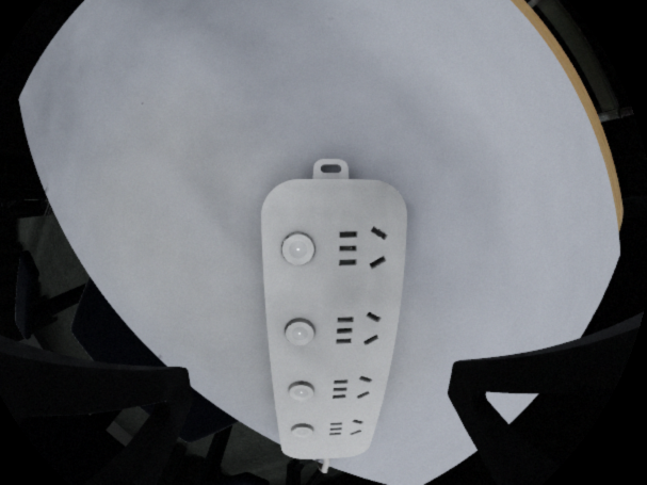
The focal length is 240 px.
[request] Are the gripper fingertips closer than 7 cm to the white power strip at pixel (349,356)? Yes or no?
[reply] yes
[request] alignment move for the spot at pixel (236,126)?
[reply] left by 4.7 cm, then up by 12.0 cm
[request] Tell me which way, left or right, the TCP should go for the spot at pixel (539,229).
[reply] right
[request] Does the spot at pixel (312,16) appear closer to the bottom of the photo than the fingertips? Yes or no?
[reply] no
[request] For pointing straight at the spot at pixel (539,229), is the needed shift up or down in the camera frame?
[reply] up
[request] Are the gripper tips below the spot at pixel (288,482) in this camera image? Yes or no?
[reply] no
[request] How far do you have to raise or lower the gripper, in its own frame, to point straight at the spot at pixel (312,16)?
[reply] up by 20.2 cm
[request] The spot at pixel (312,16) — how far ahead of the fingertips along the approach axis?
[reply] 3.2 cm
